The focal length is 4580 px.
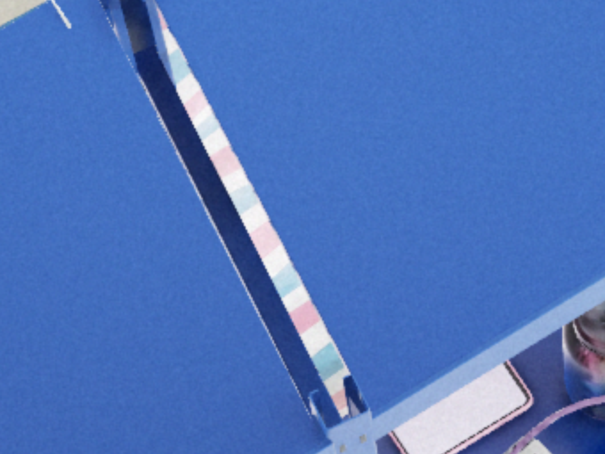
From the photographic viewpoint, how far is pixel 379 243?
10.688 ft

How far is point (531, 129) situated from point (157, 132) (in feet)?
0.882

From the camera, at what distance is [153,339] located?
3244mm

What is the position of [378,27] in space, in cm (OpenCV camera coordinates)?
(5.5, -14.4, 331.6)

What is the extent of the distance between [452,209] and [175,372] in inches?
9.07

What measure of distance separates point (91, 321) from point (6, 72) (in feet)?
0.670

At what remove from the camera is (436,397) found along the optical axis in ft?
10.678

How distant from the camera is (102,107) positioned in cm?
330.9

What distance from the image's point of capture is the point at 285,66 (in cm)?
331.0

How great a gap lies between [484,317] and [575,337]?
3.770 feet

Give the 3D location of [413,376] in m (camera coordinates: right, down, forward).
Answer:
(0.078, 0.105, 3.221)

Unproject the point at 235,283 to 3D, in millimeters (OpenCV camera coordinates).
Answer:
(-47, 40, 3254)

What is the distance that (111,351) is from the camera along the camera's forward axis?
10.638 ft

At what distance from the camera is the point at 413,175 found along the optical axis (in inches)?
128.91

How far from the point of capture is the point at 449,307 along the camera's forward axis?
3237mm

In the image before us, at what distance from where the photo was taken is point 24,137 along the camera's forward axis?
330.4cm
